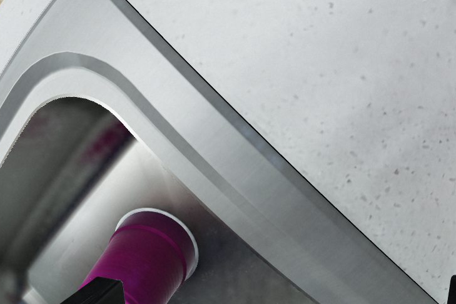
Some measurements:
> Looking down the gripper's axis, how far ahead of the tips is the surface at column 435, row 280?
~94mm.
> Looking down the gripper's axis, how far ahead of the tips is the surface at column 351, row 230?
~86mm.
> From the jaws, how far left or right is the surface at column 435, row 280?
Right 99mm.
> To get my fingers lined up with the surface at column 351, row 230, which way and how far do I move sideways?
Right 39mm.
